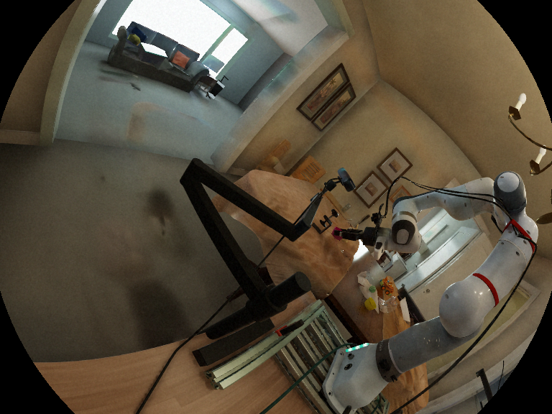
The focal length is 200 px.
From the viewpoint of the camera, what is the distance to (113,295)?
2.185 feet

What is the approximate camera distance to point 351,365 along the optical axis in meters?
0.351

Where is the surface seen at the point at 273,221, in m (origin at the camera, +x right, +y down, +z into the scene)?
(-0.005, 0.026, 0.370)

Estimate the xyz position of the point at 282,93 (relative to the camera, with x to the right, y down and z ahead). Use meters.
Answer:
(0.062, -1.165, 1.804)

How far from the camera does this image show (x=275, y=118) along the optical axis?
6.838ft

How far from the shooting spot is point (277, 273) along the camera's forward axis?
704 millimetres

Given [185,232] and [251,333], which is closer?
[251,333]

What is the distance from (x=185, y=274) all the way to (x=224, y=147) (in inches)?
62.15

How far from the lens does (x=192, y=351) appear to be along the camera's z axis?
255 millimetres

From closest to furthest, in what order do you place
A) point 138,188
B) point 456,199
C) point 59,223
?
point 456,199
point 59,223
point 138,188

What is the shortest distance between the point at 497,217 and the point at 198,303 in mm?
1378

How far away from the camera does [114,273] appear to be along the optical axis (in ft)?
2.434

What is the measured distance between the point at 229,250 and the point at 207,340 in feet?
0.654

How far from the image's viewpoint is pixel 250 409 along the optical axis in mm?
226

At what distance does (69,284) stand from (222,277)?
97.2 cm

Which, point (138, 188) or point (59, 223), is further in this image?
point (138, 188)

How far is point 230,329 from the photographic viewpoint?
0.272 metres

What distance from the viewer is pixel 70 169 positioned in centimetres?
79.7

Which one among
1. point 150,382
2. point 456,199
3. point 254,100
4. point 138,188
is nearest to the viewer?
point 150,382

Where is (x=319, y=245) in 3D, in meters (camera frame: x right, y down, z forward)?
(0.185, 0.164, 0.823)

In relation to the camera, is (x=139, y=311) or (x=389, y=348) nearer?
(x=389, y=348)

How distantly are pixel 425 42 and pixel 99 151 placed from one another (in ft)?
9.769

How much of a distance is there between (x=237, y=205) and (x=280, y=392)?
404mm
